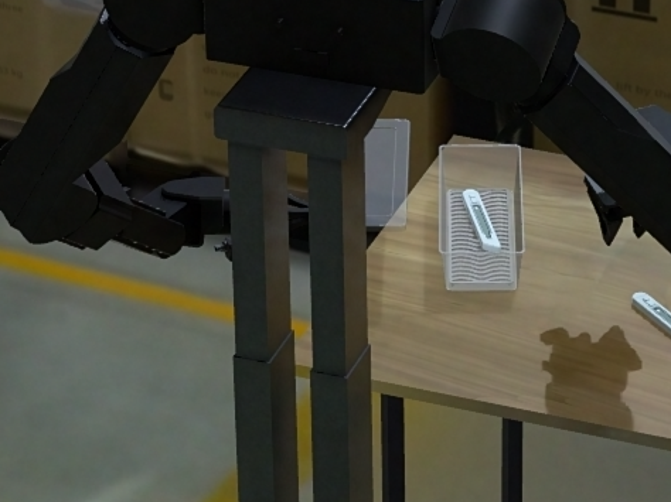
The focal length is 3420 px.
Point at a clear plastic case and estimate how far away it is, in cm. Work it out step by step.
Pixel: (499, 267)
Endpoints: (438, 217), (523, 217)
Apparent span = 523 − 438 = 85 px
Actual span ≈ 11.1 cm
Distance = focal length × actual span ÷ apparent span = 3420 × 11.1 ÷ 85 = 446.6 cm
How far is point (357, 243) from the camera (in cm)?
381.0
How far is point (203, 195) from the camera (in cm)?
431.7
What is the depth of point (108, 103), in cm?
392.6
